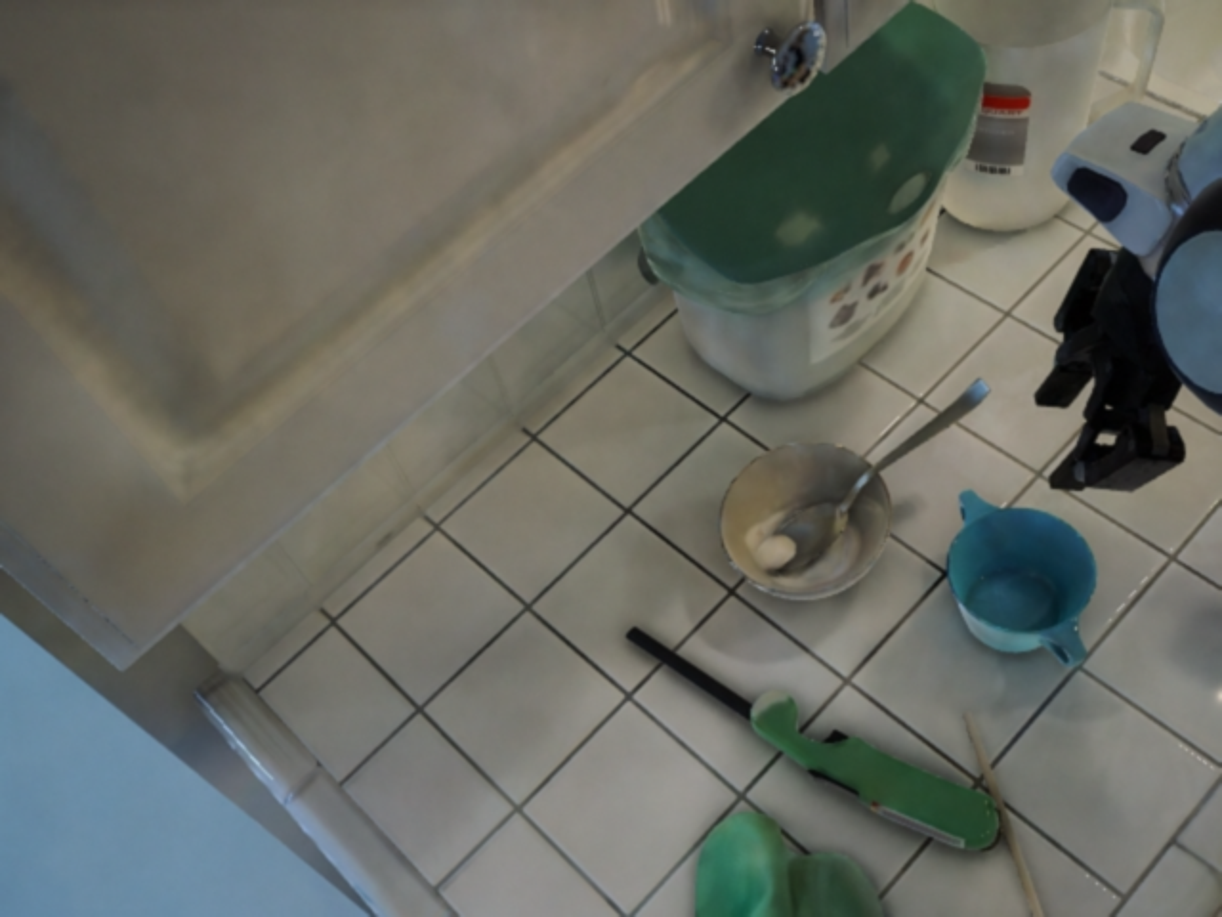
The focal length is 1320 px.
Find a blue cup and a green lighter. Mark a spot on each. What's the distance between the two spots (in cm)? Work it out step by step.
Blue cup: pixel (1026, 593), depth ≈ 94.8 cm
Green lighter: pixel (875, 786), depth ≈ 87.2 cm
Offset in the image plane ≈ 17.2 cm
Depth offset = 94.8 - 87.2 = 7.6 cm
Straight-line distance = √(offset in the image plane² + depth offset²) = √(17.2² + 7.6²) = 18.8 cm
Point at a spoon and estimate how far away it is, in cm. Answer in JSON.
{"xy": [814, 537], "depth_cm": 98.8}
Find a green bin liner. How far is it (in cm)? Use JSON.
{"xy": [715, 291], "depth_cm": 92.5}
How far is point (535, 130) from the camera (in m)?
0.48
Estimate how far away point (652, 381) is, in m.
1.12
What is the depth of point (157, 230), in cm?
38.7
